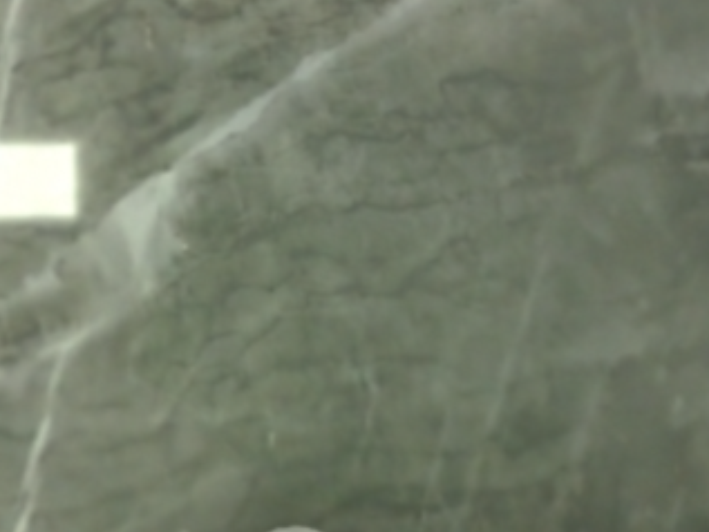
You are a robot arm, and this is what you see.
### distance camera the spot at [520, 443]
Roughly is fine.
27 centimeters

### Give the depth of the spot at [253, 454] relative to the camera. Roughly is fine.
27 centimeters

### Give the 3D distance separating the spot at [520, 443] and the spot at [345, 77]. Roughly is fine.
7 centimeters

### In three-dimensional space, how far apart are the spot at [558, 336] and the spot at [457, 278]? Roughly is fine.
2 centimeters

